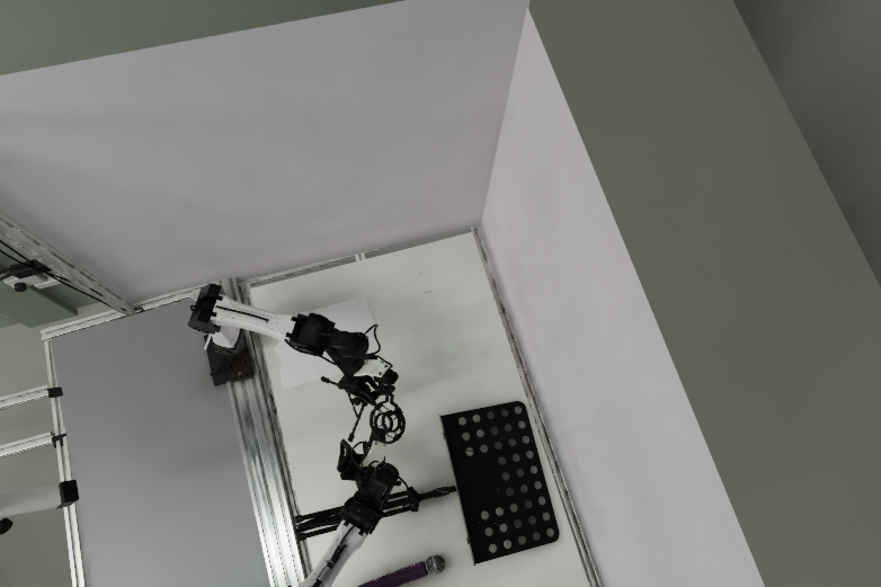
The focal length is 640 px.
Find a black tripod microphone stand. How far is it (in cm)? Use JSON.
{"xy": [398, 415], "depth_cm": 150.7}
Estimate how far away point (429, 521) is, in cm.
175.7
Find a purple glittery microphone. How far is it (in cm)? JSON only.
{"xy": [392, 581], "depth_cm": 167.4}
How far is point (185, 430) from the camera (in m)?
1.80
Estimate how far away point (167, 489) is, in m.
1.75
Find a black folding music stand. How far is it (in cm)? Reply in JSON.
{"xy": [481, 470], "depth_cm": 175.4}
